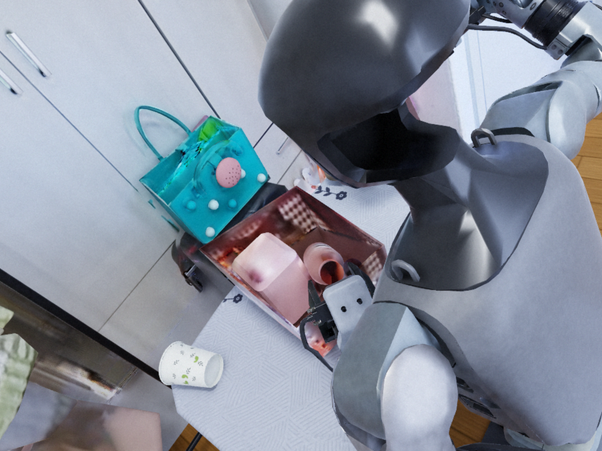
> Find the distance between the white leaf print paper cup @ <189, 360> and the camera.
~69.0 centimetres
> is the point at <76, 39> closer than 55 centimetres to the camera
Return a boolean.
false
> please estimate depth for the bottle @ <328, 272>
~59.5 centimetres
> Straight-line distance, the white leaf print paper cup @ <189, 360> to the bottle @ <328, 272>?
~28.1 centimetres
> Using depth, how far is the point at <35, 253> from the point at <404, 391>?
~107.6 centimetres
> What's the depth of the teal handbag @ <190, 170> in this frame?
~127.8 centimetres
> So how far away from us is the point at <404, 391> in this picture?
~27.0 centimetres
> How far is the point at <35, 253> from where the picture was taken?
~107.7 centimetres
